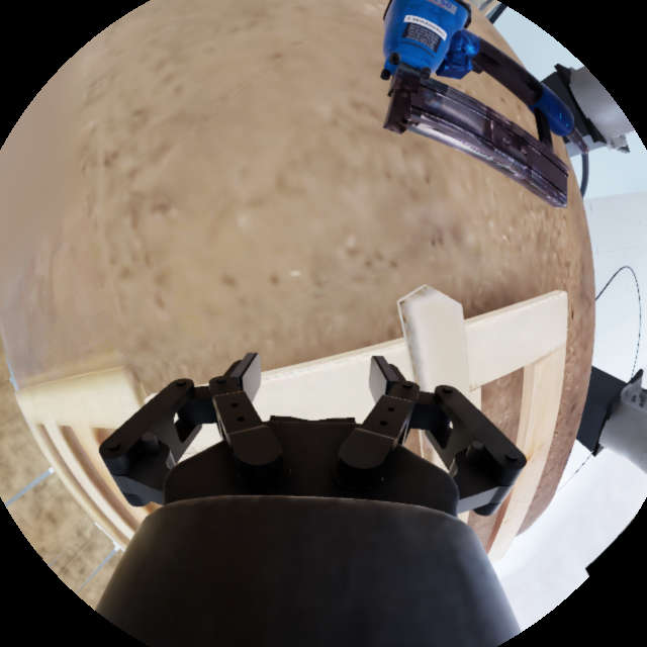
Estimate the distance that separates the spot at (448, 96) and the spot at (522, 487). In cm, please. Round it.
57 centimeters.
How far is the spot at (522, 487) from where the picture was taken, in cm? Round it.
28 centimeters.
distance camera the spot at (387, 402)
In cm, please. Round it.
9 centimeters.
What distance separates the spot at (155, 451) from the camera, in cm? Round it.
6 centimeters.
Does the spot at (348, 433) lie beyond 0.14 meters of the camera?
No.
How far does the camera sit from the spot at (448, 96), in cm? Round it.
15 centimeters.
